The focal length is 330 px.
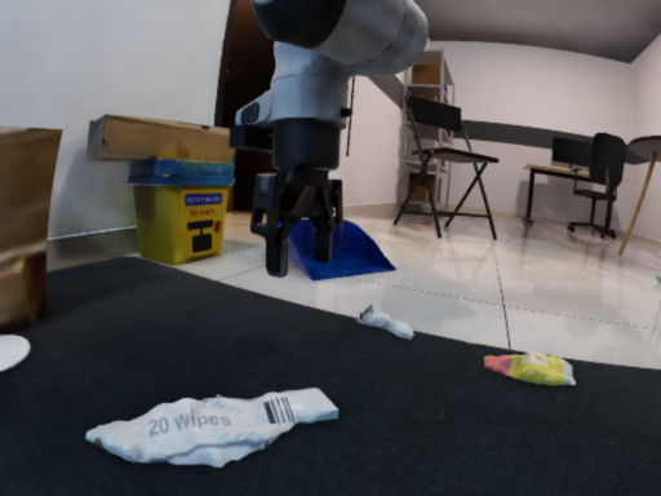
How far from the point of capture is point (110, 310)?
47.6cm

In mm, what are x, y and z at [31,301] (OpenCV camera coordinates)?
(-481, 86, 375)

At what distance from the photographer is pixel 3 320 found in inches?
12.28

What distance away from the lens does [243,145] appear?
344 millimetres

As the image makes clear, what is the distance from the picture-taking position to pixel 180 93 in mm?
928

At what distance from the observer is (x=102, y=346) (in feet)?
1.192

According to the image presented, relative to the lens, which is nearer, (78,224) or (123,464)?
(123,464)

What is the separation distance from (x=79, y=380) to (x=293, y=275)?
0.557 m

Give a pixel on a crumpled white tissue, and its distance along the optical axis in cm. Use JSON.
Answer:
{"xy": [400, 327], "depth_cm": 49.5}

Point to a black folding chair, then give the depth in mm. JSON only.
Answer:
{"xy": [431, 109], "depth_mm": 1851}

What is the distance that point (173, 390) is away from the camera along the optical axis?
0.309 meters

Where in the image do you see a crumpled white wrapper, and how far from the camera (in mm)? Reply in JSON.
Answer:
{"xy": [140, 441], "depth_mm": 212}

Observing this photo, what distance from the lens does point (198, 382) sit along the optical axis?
1.089 ft

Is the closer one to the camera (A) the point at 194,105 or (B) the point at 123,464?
(B) the point at 123,464

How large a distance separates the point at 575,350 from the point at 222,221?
0.903 metres

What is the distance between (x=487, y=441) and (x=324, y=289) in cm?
48.7

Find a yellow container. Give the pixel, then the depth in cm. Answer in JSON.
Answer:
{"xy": [176, 227], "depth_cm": 77.1}

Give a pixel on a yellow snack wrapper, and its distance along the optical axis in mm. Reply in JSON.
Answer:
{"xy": [518, 370], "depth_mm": 369}

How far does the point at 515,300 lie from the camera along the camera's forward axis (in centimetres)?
69.4

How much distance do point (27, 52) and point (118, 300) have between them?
656mm

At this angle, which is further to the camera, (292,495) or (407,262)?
(407,262)

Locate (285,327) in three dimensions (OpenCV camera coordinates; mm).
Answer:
(-69, 124, 503)
